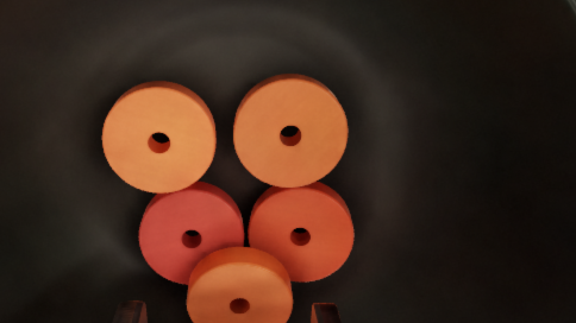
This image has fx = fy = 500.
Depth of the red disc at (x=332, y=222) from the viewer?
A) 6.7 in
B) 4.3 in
A) 6.7 in
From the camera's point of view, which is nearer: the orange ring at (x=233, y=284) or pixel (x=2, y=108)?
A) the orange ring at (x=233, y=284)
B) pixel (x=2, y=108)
B) pixel (x=2, y=108)
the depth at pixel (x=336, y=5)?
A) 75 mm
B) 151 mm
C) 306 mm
B) 151 mm
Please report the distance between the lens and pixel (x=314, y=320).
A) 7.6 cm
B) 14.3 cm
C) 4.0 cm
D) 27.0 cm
B) 14.3 cm
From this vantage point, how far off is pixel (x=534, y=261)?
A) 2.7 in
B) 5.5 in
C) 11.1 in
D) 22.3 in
B) 5.5 in
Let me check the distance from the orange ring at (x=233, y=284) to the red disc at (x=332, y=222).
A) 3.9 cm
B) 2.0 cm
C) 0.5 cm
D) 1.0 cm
A) 3.9 cm
